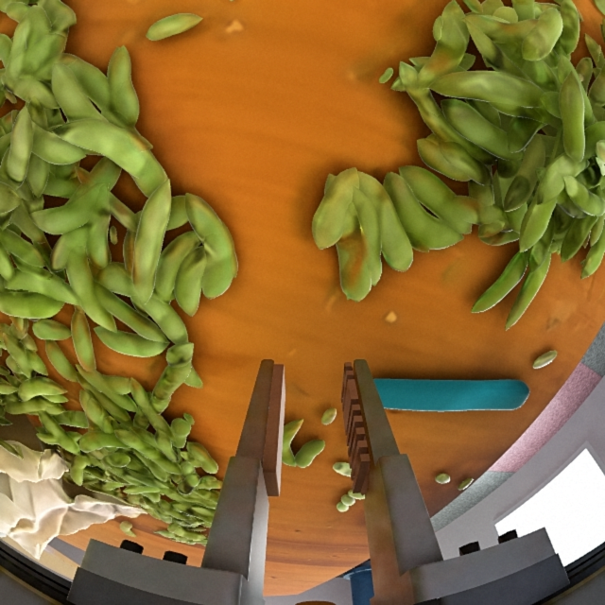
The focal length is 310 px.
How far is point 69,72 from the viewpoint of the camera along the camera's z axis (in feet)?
0.246

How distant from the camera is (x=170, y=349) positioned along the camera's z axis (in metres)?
0.138

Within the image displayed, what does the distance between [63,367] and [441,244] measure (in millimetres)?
220

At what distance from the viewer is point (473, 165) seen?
10.1 cm

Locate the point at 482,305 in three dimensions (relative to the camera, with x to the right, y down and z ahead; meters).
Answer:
(0.087, 0.002, 0.133)

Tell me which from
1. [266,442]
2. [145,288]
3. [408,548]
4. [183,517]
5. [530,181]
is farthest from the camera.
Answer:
[183,517]

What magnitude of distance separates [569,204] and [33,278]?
24.0 cm

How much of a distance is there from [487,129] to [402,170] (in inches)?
1.53

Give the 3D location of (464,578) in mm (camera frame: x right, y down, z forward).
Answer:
(24, 40, 28)

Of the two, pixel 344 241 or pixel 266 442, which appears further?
pixel 344 241

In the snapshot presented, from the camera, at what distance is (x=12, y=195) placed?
0.254 ft

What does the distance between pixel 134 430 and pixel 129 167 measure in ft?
0.494

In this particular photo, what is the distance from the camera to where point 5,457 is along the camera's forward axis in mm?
126

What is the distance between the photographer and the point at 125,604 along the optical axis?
23 millimetres

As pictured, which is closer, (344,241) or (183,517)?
(344,241)

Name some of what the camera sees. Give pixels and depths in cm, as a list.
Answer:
- pod (127, 318): 13.0 cm

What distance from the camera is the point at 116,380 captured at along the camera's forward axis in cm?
15.5

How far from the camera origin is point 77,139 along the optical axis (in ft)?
0.267
